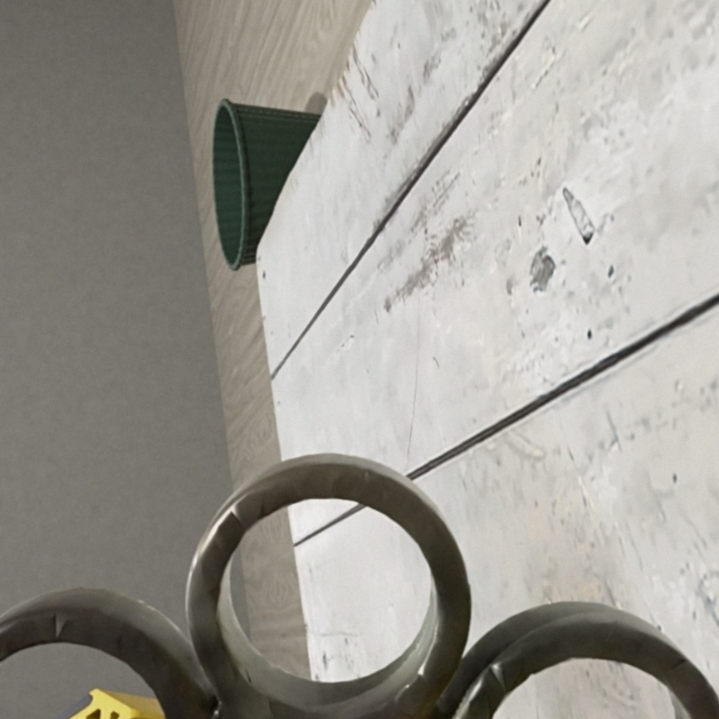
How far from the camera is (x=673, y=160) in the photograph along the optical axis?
0.801ft

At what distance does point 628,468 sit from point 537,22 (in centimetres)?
11.5

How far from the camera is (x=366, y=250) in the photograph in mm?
457

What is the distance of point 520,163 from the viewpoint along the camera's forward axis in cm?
31.5

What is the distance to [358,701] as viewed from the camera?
8.7 cm

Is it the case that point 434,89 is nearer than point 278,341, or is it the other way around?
point 434,89

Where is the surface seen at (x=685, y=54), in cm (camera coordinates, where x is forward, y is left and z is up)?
(23.7, -6.5, 6.1)

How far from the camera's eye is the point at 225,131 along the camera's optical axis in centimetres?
166.9

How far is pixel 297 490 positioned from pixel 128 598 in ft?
0.059

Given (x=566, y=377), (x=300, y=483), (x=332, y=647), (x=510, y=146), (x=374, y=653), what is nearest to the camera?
(x=300, y=483)

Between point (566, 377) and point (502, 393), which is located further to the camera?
point (502, 393)

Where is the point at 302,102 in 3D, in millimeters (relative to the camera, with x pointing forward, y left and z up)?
(1721, 85, 380)

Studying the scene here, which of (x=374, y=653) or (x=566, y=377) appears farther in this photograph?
(x=374, y=653)

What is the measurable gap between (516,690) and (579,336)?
119mm

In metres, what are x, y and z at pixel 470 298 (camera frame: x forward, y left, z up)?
(0.357, -0.034, 0.019)

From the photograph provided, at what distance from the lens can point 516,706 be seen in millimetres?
349

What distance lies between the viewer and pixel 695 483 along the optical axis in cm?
24.6

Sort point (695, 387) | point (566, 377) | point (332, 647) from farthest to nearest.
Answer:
1. point (332, 647)
2. point (566, 377)
3. point (695, 387)

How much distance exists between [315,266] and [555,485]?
9.86 inches

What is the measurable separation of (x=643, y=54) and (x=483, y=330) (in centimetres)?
11.4

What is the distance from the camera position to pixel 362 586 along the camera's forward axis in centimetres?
50.3

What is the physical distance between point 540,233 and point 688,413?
0.255 ft

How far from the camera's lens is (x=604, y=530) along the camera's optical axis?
11.27 inches
